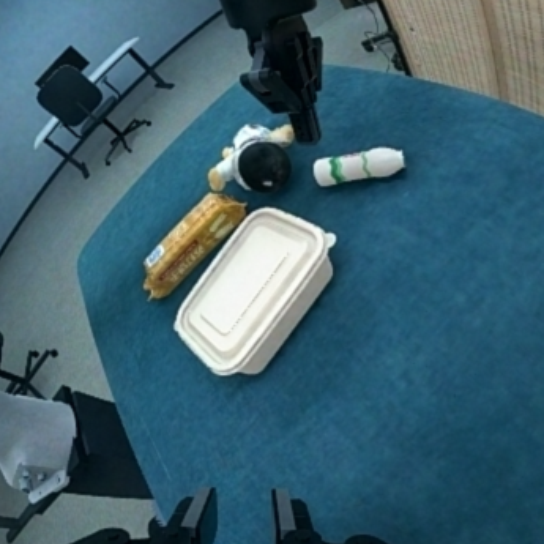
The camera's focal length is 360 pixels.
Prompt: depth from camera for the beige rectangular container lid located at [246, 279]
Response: 37.9 centimetres

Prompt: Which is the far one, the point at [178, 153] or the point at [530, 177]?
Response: The point at [178, 153]

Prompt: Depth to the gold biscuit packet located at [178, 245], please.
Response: 49.6 centimetres

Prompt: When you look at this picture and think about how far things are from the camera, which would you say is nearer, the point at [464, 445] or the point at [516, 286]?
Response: The point at [464, 445]

